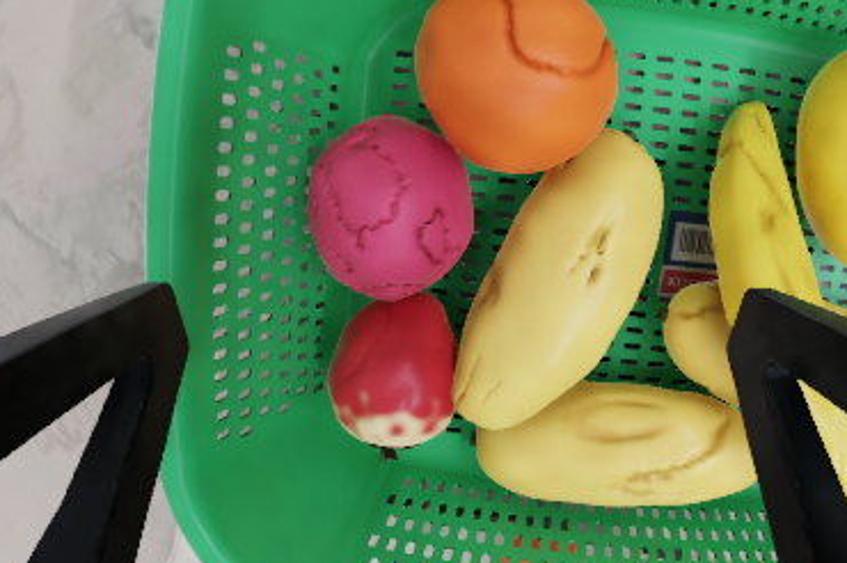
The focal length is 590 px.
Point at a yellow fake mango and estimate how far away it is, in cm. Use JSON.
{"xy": [518, 323], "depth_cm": 19.3}
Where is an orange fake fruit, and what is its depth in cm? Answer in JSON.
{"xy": [491, 76], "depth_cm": 16.2}
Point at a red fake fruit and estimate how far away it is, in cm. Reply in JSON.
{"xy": [397, 392], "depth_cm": 19.9}
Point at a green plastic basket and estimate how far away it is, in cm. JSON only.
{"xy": [301, 513], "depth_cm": 20.3}
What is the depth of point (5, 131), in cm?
28.6
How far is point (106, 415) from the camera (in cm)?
6.9
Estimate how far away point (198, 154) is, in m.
0.16
